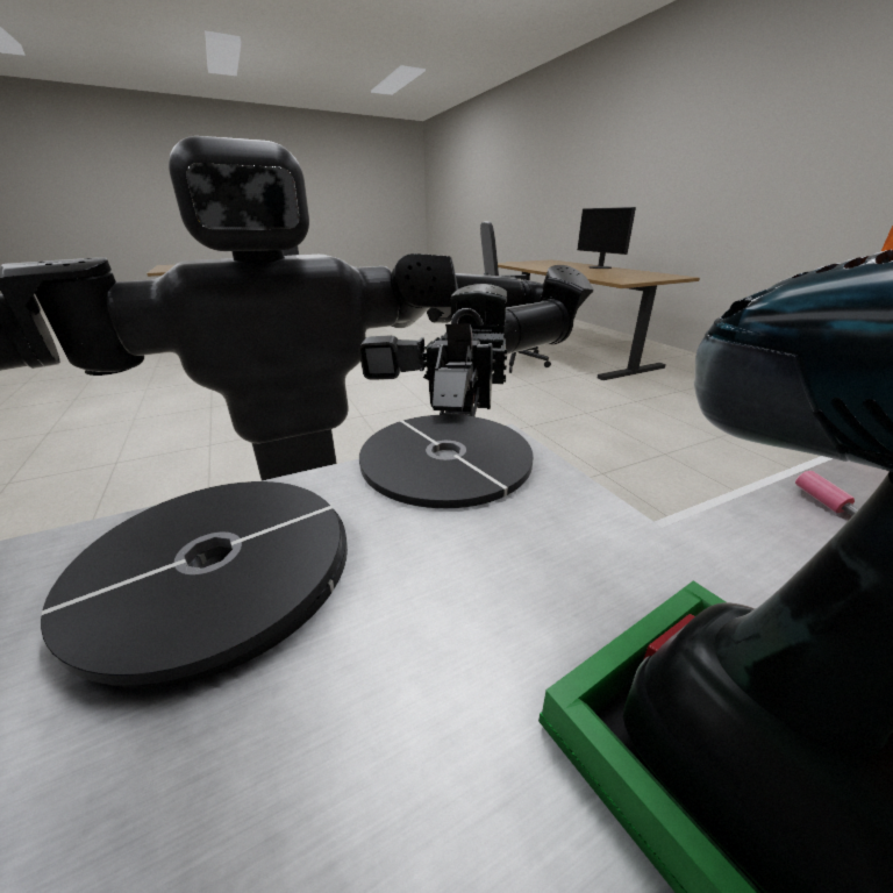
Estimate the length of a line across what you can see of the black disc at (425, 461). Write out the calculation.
Real size ≈ 13.4 cm
Edge pixels: (359, 461), (532, 461)
Apparent size = 532 − 359 = 173 px
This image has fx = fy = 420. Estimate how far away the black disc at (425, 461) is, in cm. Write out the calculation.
Depth = focal length × real size / apparent size = 420 × 13.4 / 173 = 32.5 cm
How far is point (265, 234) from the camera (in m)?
0.521
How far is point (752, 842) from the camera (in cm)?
11.1
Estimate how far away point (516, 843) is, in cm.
13.2
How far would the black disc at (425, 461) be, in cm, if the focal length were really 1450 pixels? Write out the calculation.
Depth = focal length × real size / apparent size = 1450 × 13.4 / 173 = 112.3 cm
